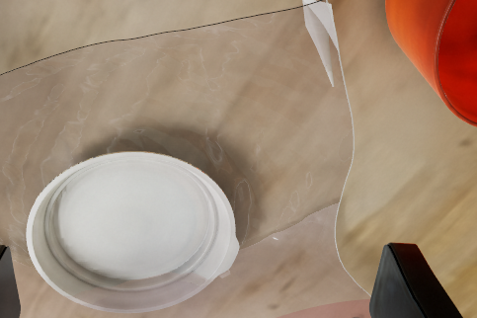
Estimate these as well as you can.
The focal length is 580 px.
Input: How far are the tips of the gripper jaws from the white lid?
1. 39.7 cm 2. 13.0 cm 3. 22.7 cm 4. 7.4 cm
Output: 2.
Input: Fingertips: closer than 6 cm to the spot at 465,87?
1. No 2. Yes
Output: 1.
Input: In this wrist-cam shot, is the spot at 373,35 on the left or the right side of the fingers?
1. left 2. right
Output: 2.
Input: What's the approach-axis offset to the spot at 373,35 from the fingertips?
1. 11.6 cm 2. 41.0 cm 3. 21.8 cm 4. 77.2 cm
Output: 1.
